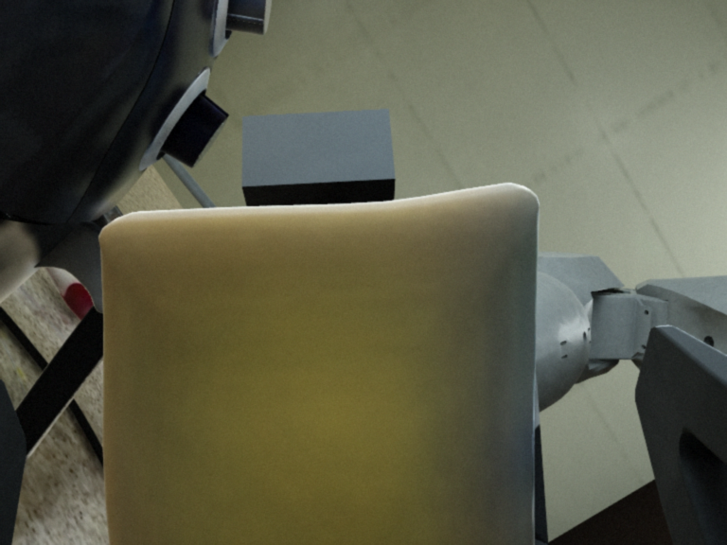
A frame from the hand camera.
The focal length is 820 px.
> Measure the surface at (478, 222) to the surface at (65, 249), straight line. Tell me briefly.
Approximately 305 mm.
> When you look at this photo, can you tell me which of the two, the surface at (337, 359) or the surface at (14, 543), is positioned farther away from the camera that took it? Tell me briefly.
Probably the surface at (14, 543).
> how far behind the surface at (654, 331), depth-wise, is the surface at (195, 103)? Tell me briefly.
The surface at (195, 103) is farther by 269 mm.
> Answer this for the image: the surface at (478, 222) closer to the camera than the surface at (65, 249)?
yes
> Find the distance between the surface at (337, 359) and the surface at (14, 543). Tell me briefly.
About 384 mm, straight-line.
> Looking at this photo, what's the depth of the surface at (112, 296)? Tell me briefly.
125 mm from the camera.
